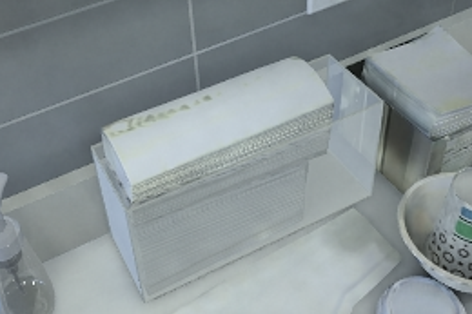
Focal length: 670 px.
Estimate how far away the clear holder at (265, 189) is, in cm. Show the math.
Actual size ≈ 32.5 cm
Opposite edges: (109, 227), (381, 122)
Size in pixels = √((381 - 109)² + (227 - 122)²) = 292 px
Depth = focal length · actual size / size in pixels = 670 · 32.5 / 292 = 74.6 cm
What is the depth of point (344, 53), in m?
0.883
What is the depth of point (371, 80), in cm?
83.4
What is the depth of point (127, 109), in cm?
75.6
